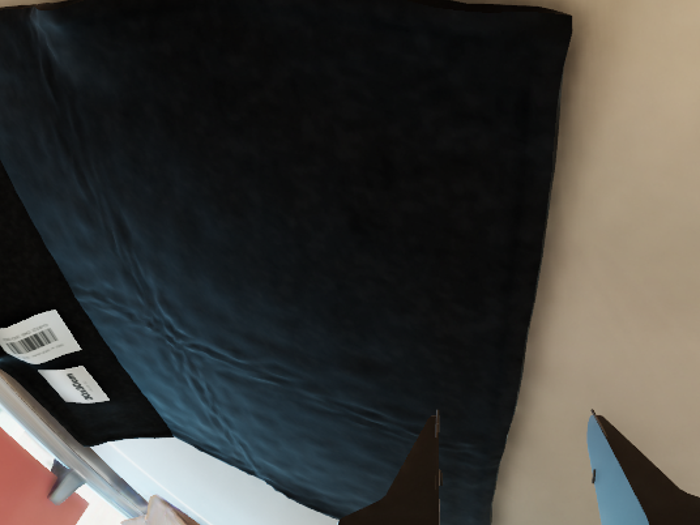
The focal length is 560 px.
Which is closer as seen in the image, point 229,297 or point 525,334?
point 525,334

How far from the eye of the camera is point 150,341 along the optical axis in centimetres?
26.6

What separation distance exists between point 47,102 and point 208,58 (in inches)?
3.40

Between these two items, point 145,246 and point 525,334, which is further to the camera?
point 145,246

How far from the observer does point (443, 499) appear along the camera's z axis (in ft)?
0.732

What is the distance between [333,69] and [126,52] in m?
0.062

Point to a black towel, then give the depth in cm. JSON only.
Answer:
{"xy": [214, 212], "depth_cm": 15.9}

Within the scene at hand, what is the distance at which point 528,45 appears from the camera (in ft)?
0.257

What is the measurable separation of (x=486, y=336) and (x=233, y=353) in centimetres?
12.0

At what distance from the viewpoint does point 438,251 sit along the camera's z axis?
12.4 cm

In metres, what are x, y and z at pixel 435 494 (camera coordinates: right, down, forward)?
(0.011, 0.030, 0.068)

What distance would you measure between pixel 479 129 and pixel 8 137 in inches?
7.82

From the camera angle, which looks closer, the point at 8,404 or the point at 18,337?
the point at 18,337

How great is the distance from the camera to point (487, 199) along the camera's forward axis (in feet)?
0.353

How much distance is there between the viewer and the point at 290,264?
15.8cm

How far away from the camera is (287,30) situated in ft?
0.339

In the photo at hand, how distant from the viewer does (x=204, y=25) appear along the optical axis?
0.113 m

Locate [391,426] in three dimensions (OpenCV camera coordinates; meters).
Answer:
(0.014, 0.060, 0.197)
